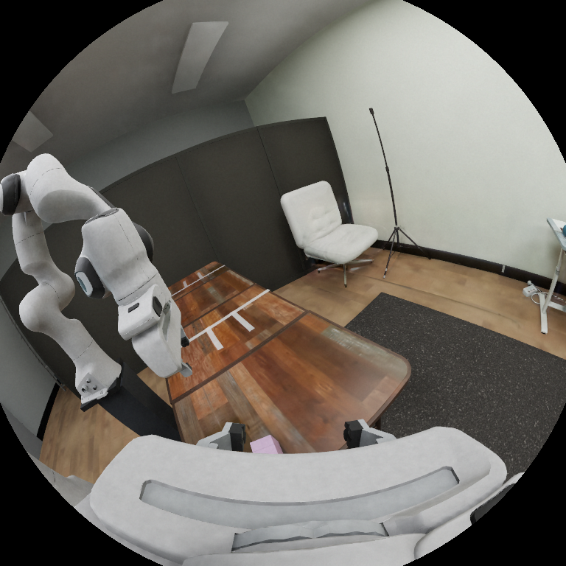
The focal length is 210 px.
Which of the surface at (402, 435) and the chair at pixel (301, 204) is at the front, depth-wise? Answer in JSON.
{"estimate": "surface at (402, 435)"}
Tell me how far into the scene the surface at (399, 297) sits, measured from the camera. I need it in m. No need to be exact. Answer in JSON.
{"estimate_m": 1.65}
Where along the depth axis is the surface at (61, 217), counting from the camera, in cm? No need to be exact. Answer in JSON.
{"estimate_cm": 25}
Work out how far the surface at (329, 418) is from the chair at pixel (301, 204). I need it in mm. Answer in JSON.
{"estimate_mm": 1858}
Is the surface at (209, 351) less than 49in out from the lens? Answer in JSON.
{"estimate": true}
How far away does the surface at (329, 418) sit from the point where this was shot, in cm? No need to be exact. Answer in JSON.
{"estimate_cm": 40}
